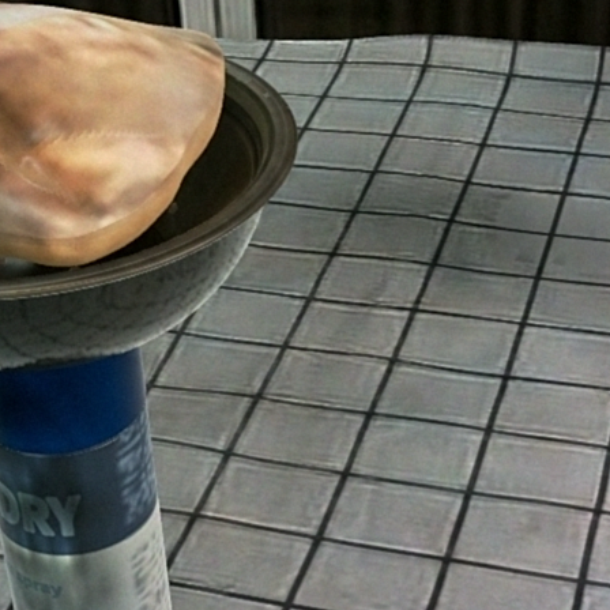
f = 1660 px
the bread at pixel (11, 153)–the spot at pixel (6, 172) distance: 0.4 centimetres
further back: the bread at pixel (11, 153) or the spot at pixel (82, 493): the spot at pixel (82, 493)
deeper object, the spot at pixel (331, 543) vs the spot at pixel (31, 57): the spot at pixel (331, 543)
